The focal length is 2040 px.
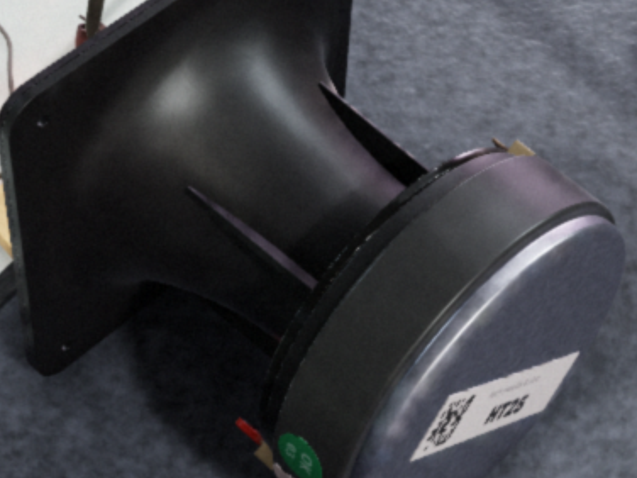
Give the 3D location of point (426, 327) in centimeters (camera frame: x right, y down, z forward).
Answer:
(1.9, 1.5, 35.4)

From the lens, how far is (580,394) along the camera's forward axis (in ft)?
1.432

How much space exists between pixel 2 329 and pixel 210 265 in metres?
0.071

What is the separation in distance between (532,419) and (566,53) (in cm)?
11.6

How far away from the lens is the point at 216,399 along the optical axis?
437 millimetres

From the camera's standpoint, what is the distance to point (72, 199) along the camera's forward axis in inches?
15.60

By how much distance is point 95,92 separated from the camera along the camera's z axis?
382 millimetres

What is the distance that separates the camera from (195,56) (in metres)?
0.392

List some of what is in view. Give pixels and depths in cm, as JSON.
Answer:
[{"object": "horn tweeter", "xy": [426, 385], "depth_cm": 35.7}]

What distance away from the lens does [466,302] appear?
1.169 ft

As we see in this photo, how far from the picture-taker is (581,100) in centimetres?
49.0

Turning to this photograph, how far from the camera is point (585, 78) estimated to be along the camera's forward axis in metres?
0.494

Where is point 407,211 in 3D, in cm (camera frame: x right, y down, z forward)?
(1.6, -0.5, 36.7)
